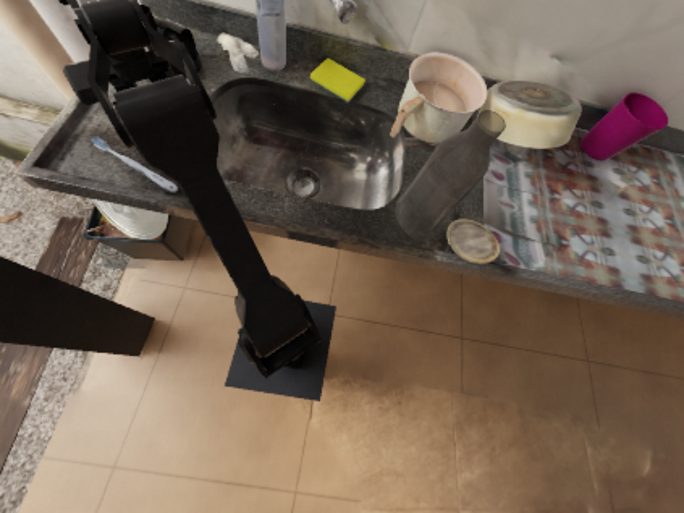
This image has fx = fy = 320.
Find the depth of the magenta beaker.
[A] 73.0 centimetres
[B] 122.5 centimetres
A
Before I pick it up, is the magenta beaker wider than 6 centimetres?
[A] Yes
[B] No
A
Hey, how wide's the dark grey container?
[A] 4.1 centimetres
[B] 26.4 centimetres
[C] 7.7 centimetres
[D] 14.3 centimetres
C
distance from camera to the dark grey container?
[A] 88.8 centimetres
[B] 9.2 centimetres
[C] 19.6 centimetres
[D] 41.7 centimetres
D
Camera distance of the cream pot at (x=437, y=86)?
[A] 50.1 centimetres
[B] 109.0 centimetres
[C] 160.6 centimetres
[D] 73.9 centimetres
D
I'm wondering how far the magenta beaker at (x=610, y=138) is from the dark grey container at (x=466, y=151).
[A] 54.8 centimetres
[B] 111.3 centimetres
A
